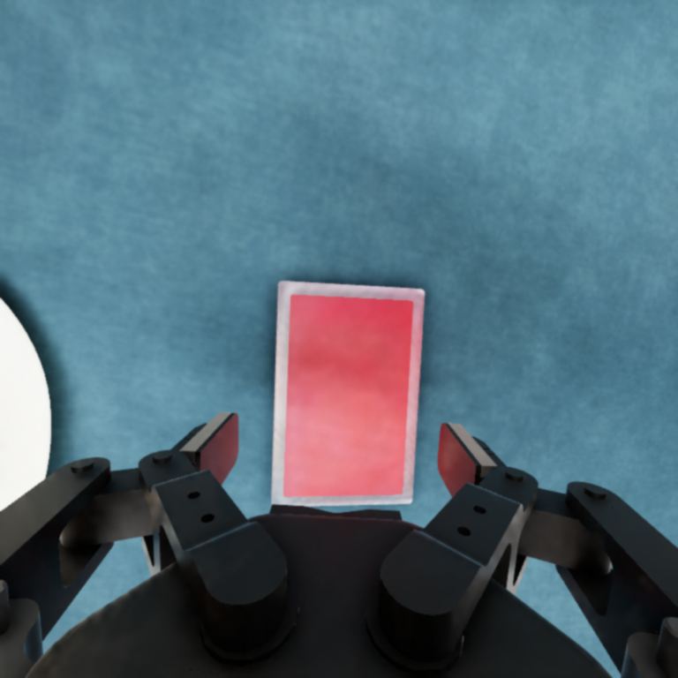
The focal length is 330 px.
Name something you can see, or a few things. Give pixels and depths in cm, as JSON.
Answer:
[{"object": "red flat box", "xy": [352, 372], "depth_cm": 18.3}]

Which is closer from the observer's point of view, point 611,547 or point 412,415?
point 611,547

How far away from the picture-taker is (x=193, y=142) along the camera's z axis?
16.6 cm

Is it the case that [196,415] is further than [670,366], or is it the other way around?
[670,366]

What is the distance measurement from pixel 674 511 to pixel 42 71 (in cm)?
45.8

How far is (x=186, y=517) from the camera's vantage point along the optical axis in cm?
6.5

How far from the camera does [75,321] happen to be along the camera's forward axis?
0.170 metres

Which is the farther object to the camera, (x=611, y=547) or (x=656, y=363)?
(x=656, y=363)

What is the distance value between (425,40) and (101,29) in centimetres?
15.7

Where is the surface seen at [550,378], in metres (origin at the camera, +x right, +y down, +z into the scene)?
(0.134, 0.025, 0.210)

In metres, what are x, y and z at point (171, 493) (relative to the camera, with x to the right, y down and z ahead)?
(-0.036, 0.033, 0.072)

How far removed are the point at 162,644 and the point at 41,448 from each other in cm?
16.4

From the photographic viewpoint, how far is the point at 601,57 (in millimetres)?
186

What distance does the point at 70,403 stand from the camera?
176 millimetres

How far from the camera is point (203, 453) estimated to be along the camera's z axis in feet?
0.345

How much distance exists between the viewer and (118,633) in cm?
4.9

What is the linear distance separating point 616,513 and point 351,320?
0.127 meters

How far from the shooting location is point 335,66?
0.169m
